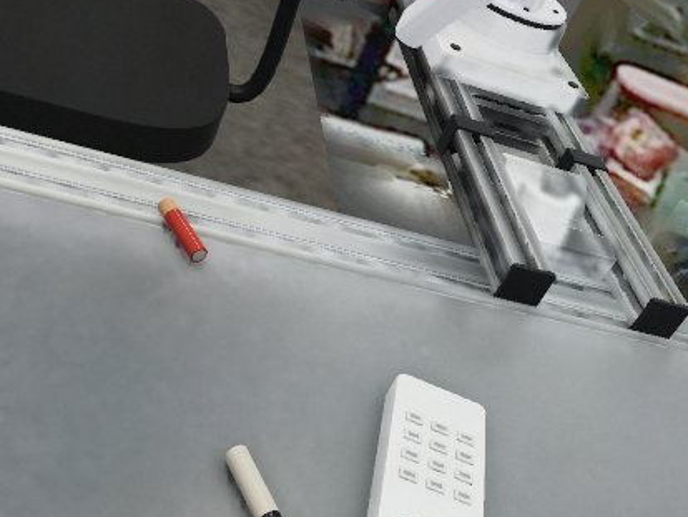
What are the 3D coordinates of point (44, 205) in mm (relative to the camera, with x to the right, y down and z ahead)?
(-157, -28, 478)

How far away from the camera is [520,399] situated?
0.504 m

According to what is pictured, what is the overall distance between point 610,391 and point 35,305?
32.6 cm

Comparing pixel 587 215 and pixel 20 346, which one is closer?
pixel 20 346

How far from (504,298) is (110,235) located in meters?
0.244

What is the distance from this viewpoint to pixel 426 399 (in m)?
0.447

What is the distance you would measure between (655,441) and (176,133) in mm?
768

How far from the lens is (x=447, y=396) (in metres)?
0.455

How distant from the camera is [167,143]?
3.741 ft

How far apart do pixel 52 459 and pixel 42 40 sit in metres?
0.927

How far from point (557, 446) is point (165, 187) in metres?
0.260

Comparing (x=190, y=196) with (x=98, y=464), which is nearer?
(x=98, y=464)

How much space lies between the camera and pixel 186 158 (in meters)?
1.180

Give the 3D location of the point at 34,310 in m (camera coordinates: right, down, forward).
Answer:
(-0.142, 0.024, 0.418)

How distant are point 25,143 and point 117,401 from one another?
19.2 centimetres

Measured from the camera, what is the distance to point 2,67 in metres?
1.088

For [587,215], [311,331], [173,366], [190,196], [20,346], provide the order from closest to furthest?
[20,346] → [173,366] → [311,331] → [190,196] → [587,215]

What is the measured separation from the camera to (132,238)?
484 mm

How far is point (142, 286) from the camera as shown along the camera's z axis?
458 mm

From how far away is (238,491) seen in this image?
1.260 feet

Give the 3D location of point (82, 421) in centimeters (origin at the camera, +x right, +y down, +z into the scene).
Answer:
(-10.8, 6.7, 38.1)

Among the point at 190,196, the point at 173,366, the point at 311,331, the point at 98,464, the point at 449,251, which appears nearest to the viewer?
the point at 98,464

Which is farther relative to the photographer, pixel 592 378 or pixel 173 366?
pixel 592 378
